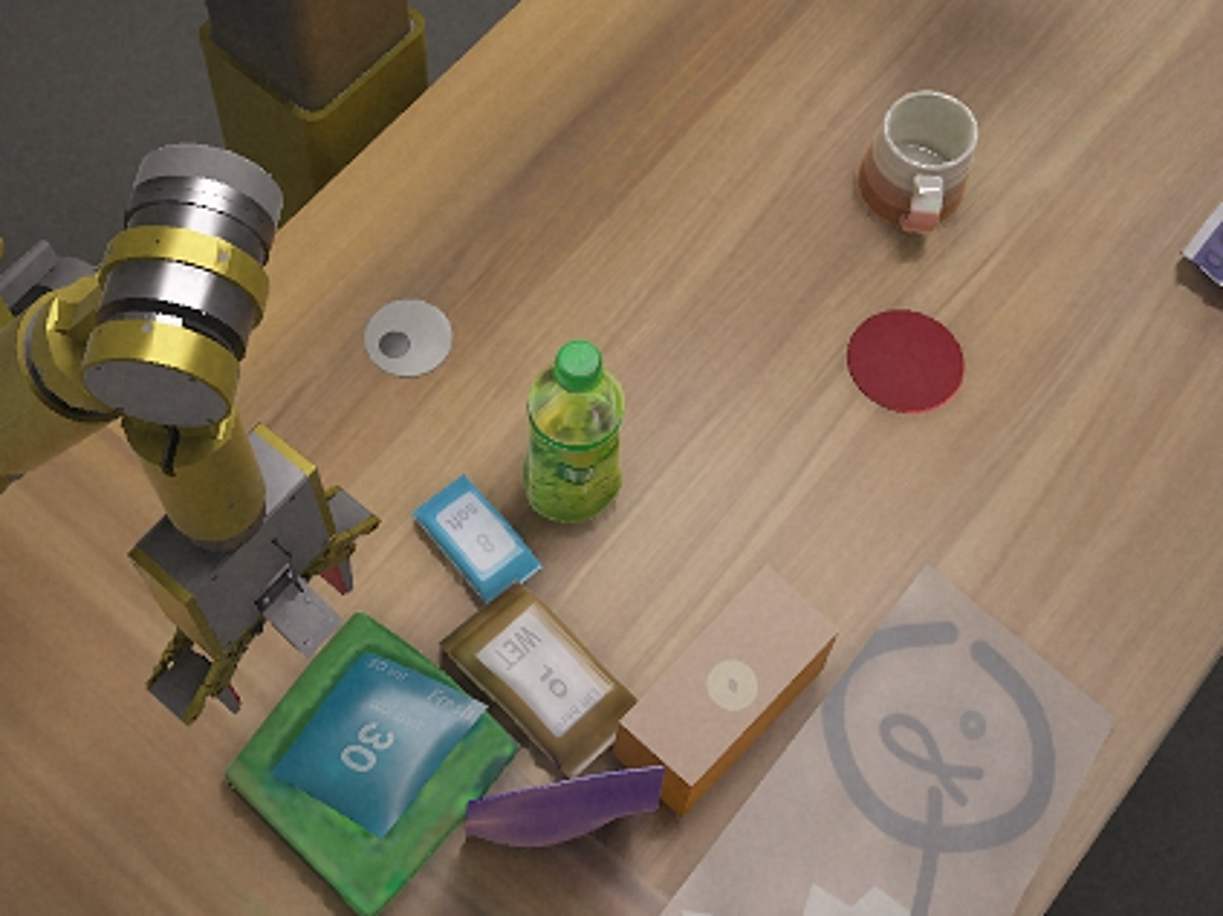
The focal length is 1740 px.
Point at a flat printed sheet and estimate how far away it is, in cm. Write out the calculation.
Pixel: (935, 813)
Edges: (794, 740), (1014, 906)
Apparent size = √((1014 − 794)² + (906 − 740)²) = 276 px
Physical size ≈ 17.4 cm
Depth = focal length × physical size ÷ apparent size = 1740 × 17.4 ÷ 276 = 109.7 cm
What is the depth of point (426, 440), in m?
1.297
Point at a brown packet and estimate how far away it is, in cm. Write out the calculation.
Pixel: (573, 712)
Edges: (478, 610), (609, 745)
Apparent size = √((609 − 478)² + (745 − 610)²) = 188 px
Physical size ≈ 13.0 cm
Depth = focal length × physical size ÷ apparent size = 1740 × 13.0 ÷ 188 = 120.3 cm
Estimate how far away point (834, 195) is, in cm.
139.5
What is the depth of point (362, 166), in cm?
141.3
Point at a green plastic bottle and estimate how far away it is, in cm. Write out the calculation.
Pixel: (582, 481)
Edges: (529, 440), (621, 444)
Apparent size = √((621 − 529)² + (444 − 440)²) = 92 px
Physical size ≈ 6.2 cm
Depth = focal length × physical size ÷ apparent size = 1740 × 6.2 ÷ 92 = 117.3 cm
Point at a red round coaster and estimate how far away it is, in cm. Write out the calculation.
Pixel: (897, 362)
Edges: (847, 361), (962, 361)
Apparent size = 962 − 847 = 115 px
Physical size ≈ 8.7 cm
Depth = focal length × physical size ÷ apparent size = 1740 × 8.7 ÷ 115 = 131.6 cm
